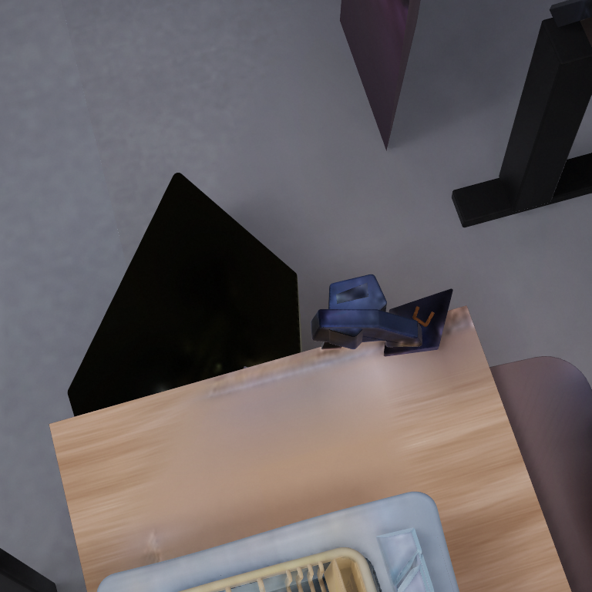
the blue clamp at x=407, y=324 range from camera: 98.9cm
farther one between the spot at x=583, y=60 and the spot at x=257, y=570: the spot at x=583, y=60
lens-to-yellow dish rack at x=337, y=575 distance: 87.7cm
